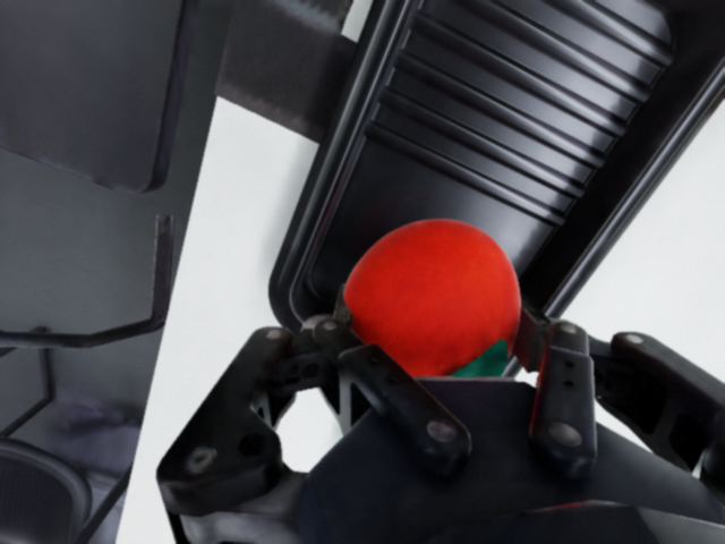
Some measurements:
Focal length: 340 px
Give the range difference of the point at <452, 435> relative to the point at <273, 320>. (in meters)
-0.152 m
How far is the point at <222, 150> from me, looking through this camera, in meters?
0.184 m
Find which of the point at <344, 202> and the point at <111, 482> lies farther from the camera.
the point at <111, 482>
